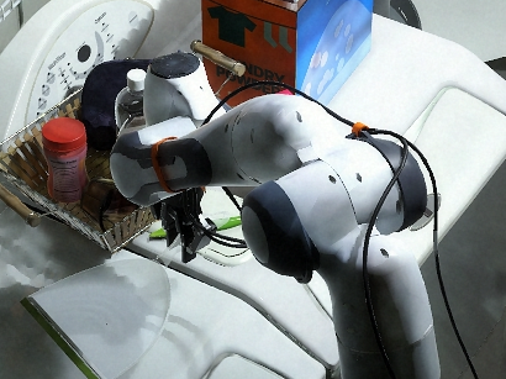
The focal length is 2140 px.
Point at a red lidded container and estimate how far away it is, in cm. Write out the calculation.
Pixel: (69, 183)
Endpoints: (62, 117), (70, 202)
Size in the image = √((70 − 62)² + (202 − 117)²) = 85 px
Real size ≈ 13.3 cm
Distance from the camera = focal length × real size / size in the image = 2140 × 13.3 / 85 = 334.8 cm
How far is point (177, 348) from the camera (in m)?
3.06
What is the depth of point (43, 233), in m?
3.25
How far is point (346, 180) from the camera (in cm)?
240.5
